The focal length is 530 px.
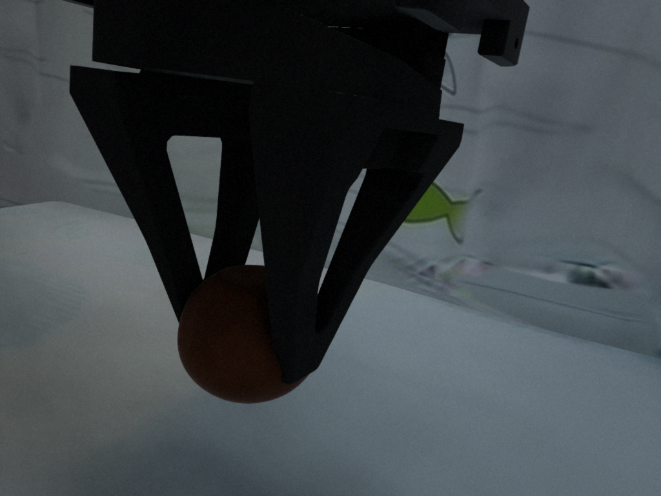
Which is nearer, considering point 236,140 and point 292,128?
point 292,128

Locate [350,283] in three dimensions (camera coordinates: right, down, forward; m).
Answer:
(0.005, 0.010, 0.142)

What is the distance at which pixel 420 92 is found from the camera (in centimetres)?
11.4

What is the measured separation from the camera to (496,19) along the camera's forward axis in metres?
0.118

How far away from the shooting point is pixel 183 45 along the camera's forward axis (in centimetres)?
10.8

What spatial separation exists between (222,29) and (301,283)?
0.054 metres

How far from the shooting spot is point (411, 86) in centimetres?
11.0

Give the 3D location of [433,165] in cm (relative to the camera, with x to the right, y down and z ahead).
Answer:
(2.7, -2.1, 13.8)

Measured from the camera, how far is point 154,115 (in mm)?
129

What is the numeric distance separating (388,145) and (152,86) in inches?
2.30

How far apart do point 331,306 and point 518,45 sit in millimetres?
80

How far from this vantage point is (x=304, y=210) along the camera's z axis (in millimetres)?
104

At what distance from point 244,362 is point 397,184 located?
0.200 ft

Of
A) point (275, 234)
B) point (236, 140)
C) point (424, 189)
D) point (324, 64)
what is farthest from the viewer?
point (236, 140)

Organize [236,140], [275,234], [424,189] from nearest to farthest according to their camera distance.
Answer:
[275,234]
[424,189]
[236,140]

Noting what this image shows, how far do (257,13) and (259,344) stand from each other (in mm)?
76

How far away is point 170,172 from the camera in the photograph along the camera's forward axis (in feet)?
0.449

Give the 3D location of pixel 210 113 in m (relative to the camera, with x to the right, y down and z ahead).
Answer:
(-0.033, -0.037, 0.145)

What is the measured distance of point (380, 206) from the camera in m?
0.142

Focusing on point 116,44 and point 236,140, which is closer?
point 116,44

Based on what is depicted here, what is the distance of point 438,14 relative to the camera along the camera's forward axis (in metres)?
0.086

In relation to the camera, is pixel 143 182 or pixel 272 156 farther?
pixel 143 182

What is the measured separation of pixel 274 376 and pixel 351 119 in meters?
0.073
